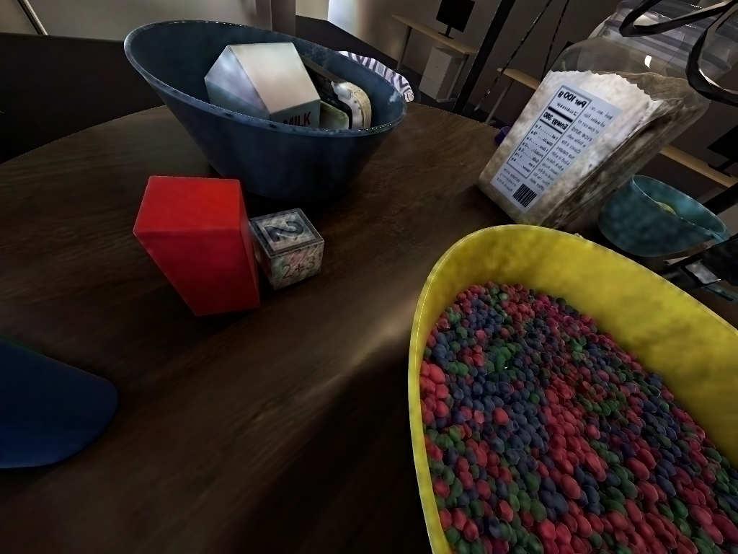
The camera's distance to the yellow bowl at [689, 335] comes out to 0.116 m.
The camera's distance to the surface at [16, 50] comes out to 0.738 m.
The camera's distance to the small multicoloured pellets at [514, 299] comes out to 0.128 m.
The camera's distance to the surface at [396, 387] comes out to 0.122 m.
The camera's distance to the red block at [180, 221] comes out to 0.079 m.
